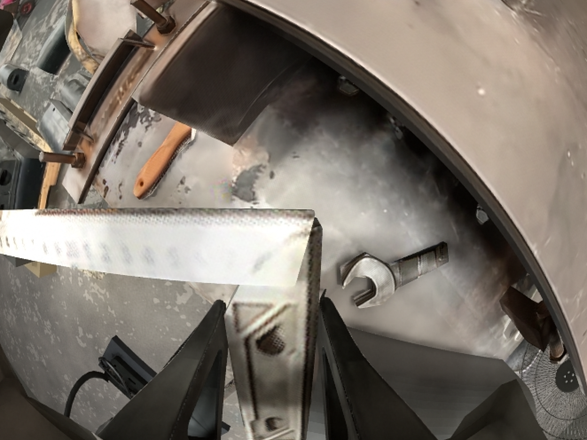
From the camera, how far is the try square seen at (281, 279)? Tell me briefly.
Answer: Roughly 8.2 cm from the viewpoint.
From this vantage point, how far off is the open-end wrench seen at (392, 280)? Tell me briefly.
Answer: It's 25.0 cm away.
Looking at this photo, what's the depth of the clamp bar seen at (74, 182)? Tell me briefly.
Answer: Its depth is about 26.1 cm.
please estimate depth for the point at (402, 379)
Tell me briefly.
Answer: Close to 19.0 cm.
